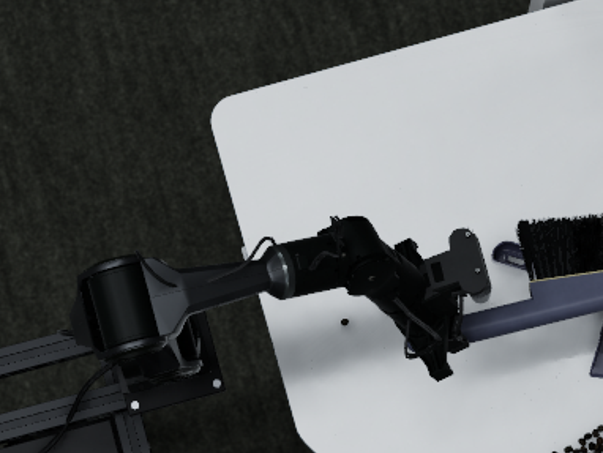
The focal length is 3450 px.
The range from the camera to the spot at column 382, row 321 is 3.91 m.
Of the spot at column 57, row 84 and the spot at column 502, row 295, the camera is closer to the spot at column 502, row 295.
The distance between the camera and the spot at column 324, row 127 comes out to 3.94 m.
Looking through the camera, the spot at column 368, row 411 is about 3.89 m away.
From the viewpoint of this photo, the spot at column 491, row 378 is 3.90 m away.
